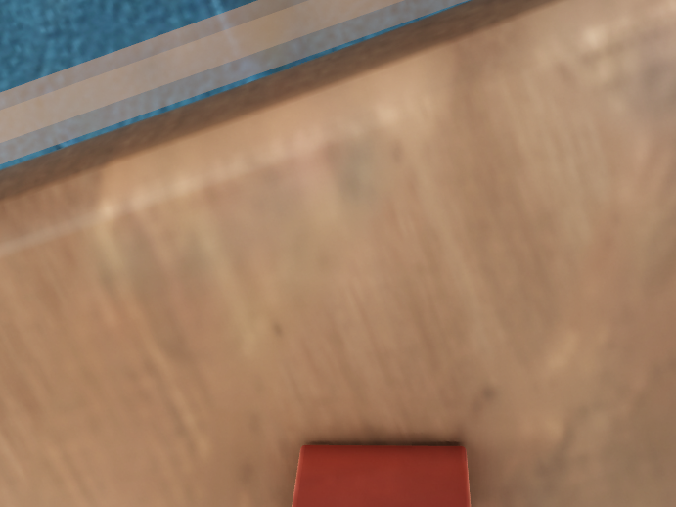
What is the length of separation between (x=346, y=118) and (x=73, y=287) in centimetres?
5.4

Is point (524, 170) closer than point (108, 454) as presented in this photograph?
Yes

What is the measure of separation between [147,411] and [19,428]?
0.074ft

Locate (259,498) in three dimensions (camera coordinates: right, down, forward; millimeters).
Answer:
(-14, 44, 224)

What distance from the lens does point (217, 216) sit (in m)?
0.203

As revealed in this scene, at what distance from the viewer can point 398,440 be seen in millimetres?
218

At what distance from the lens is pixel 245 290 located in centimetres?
20.8

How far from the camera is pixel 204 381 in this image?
8.46 inches

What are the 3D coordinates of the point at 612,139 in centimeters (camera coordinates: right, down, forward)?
(4.3, -1.8, 19.4)

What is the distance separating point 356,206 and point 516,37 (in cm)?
3.7

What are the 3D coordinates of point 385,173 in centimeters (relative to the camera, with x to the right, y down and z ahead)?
(0.8, -1.3, 19.9)

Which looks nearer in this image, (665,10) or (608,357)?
(665,10)

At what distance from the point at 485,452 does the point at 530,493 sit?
1.2 cm

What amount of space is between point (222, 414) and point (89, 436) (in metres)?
0.024

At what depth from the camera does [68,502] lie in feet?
0.741

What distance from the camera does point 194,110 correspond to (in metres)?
0.209

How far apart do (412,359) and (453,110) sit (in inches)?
1.75

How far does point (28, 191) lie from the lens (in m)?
0.208

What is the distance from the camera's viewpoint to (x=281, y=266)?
0.206m

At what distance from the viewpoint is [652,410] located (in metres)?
0.213
